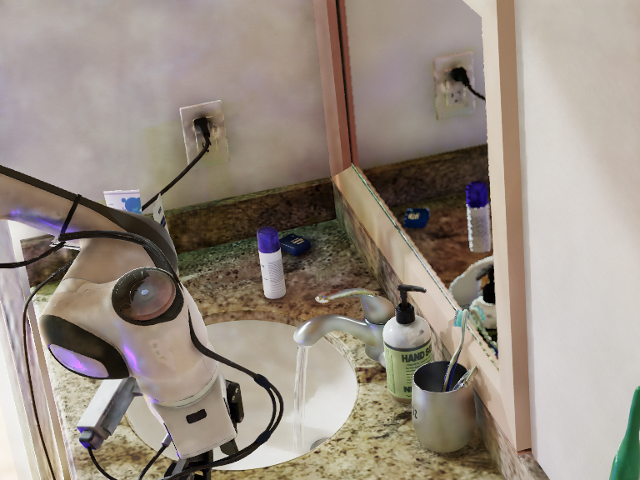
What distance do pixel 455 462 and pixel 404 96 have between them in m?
0.519

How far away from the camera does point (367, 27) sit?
7.548 ft

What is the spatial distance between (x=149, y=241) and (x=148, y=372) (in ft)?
0.440

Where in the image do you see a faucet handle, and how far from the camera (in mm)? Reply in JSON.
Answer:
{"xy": [374, 305], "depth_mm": 2287}

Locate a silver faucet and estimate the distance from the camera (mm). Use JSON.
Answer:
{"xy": [377, 352], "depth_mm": 2314}

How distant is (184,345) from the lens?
1.539m

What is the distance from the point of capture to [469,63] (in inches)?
73.28

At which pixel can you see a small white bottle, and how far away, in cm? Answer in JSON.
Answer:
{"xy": [274, 271], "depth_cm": 248.3}

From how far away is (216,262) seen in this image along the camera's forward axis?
263.3 cm

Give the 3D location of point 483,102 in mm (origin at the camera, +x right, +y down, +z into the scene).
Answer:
(196, -165, 1840)

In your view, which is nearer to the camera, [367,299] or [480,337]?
[480,337]

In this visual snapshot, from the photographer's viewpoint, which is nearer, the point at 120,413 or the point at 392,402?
the point at 120,413

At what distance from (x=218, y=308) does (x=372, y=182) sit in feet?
1.059

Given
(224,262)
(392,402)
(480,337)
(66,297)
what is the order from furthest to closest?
(224,262)
(392,402)
(480,337)
(66,297)

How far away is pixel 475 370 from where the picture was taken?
2049mm

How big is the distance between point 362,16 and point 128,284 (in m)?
0.910

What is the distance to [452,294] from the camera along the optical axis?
84.63 inches

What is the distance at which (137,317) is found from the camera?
1.505 m

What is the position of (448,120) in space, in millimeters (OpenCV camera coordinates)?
(167, -155, 1994)

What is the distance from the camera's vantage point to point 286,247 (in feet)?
8.630
